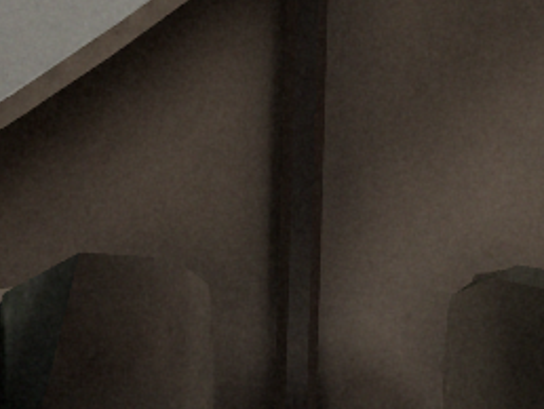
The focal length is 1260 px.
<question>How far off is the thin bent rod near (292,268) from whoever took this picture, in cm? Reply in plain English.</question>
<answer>The thin bent rod near (292,268) sits about 10 cm away.</answer>
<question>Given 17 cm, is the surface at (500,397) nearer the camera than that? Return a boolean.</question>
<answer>true</answer>
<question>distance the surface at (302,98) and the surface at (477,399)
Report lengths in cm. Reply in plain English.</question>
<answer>About 3 cm apart.</answer>
